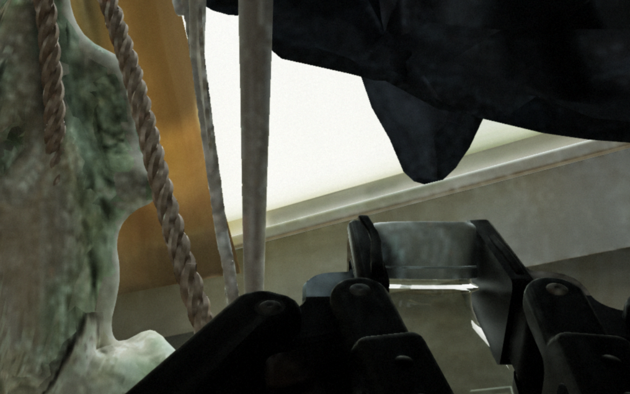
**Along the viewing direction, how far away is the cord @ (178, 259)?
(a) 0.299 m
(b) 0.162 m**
a

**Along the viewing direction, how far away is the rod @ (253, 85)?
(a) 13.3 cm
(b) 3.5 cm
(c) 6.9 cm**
a

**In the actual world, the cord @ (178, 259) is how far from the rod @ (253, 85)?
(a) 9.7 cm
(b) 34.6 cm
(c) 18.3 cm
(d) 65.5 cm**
c

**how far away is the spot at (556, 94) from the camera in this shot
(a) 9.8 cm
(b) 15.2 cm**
b

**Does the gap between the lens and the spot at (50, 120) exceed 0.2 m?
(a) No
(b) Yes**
b

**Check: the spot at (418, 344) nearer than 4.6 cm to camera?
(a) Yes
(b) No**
b

